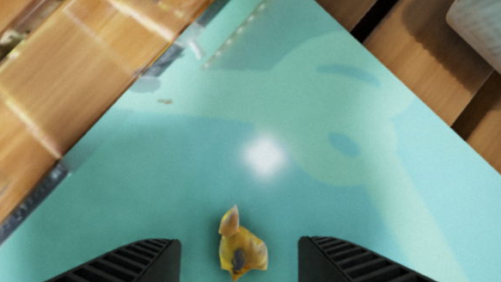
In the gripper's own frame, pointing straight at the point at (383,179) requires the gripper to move up.
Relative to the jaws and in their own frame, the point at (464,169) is 11.5 centimeters right, 3.3 centimeters up and 2.4 centimeters forward.
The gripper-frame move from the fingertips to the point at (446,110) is 11.4 centimeters right, 6.4 centimeters up and 2.8 centimeters forward.
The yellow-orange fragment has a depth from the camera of 8.7 centimeters.
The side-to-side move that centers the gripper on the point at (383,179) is 7.4 centimeters right.
